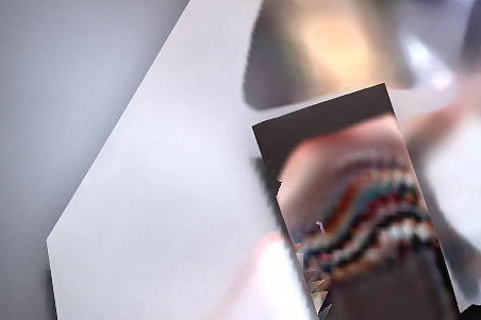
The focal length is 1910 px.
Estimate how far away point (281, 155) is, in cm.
50.5
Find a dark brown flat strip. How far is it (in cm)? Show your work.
Pixel: (364, 200)
Endpoints: (307, 286), (438, 241)
Apparent size = √((438 − 307)² + (286 − 241)²) = 139 px
Actual size ≈ 3.8 cm
Depth = focal length × actual size ÷ apparent size = 1910 × 3.8 ÷ 139 = 52.2 cm
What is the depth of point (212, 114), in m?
0.525
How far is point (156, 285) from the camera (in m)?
0.505
